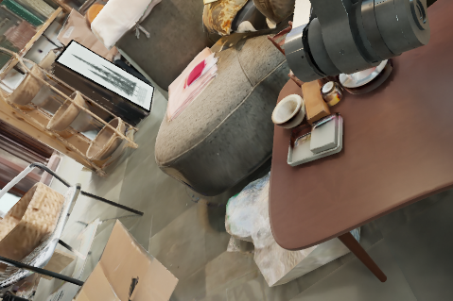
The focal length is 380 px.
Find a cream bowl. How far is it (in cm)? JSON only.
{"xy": [285, 110], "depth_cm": 121.6}
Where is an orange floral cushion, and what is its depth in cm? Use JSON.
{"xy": [228, 22], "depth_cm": 159.1}
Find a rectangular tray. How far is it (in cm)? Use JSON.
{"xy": [313, 136], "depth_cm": 105.4}
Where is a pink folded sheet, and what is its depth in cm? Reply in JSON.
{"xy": [176, 97], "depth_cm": 179.2}
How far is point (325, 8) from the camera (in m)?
0.385
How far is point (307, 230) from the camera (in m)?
0.904
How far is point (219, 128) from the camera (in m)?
1.554
